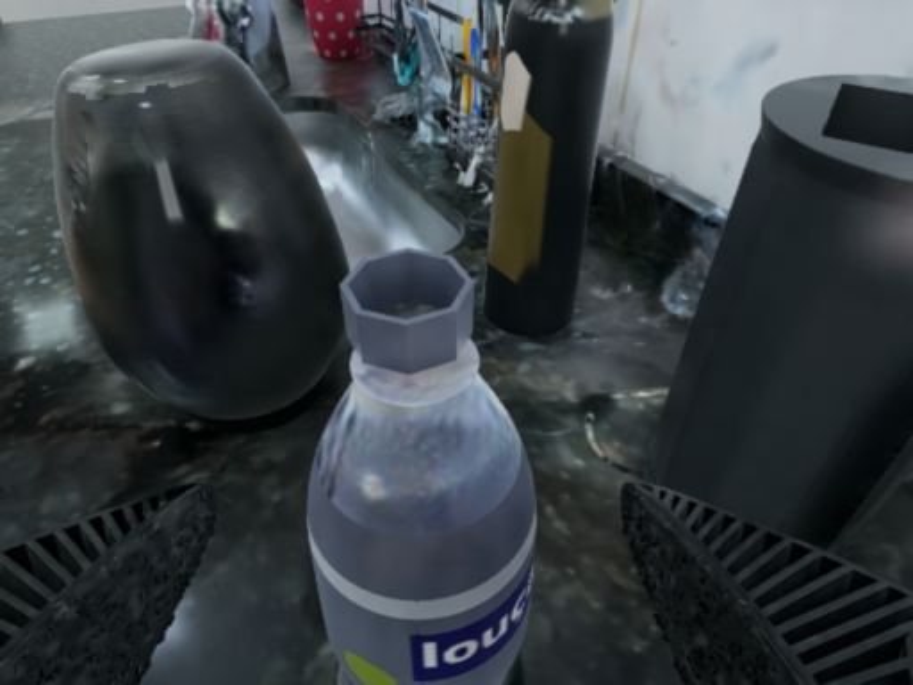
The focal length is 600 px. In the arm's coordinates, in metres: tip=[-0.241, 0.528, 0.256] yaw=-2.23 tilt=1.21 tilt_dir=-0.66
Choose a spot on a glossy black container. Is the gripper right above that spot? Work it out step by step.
Glossy black container: pixel (157, 207)
Going straight down, the gripper lands: below the picture
Gap right in the picture ≈ -0.116 m
Gap up in the picture ≈ 0.138 m
Picture right, in the arm's axes = (cos(yaw), sin(yaw)) = (cos(-2.23), sin(-2.23)) = (-0.612, -0.790)
Picture up, in the arm's axes = (-sin(yaw), cos(yaw)) = (0.790, -0.612)
Move = gap right · picture right + gap up · picture up = -0.116 · (-0.612, -0.790) + 0.138 · (0.790, -0.612) = (0.180, 0.007) m
Target = tip + move = (-0.241, 0.528) + (0.180, 0.007) = (-0.061, 0.535) m
Length of the move = √(0.180² + 0.007²) = 0.180 m
Lined up (within 0.02 m)? 0.180 ≥ 0.02, so no
